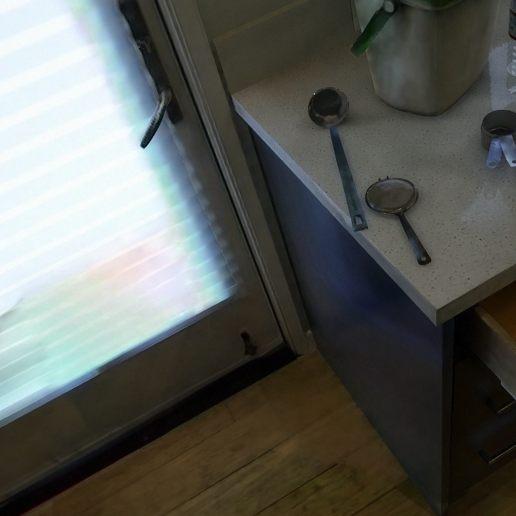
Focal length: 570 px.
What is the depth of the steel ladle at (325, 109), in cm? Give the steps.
Physical span ≈ 6.7 cm
Edges: (313, 122), (343, 92)
Span in the image = √((343 − 313)² + (122 − 92)²) = 42 px
Depth = focal length × physical span ÷ span in the image = 570 × 6.7 ÷ 42 = 90.9 cm
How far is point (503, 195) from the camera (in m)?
0.778
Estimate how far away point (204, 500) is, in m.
1.548
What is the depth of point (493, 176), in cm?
80.3
